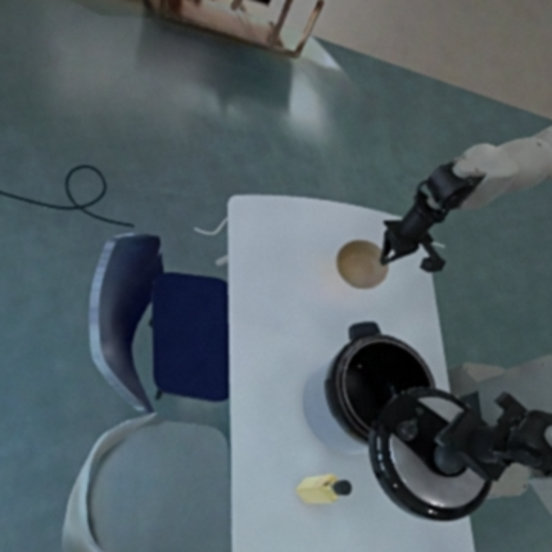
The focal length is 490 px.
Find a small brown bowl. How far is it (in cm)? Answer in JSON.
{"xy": [357, 262], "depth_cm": 111.4}
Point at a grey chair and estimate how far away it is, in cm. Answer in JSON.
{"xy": [178, 532], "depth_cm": 132.8}
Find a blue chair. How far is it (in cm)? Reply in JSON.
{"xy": [115, 318], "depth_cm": 154.1}
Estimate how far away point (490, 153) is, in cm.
93.8
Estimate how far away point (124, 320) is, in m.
1.648
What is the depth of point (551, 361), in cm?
127.1
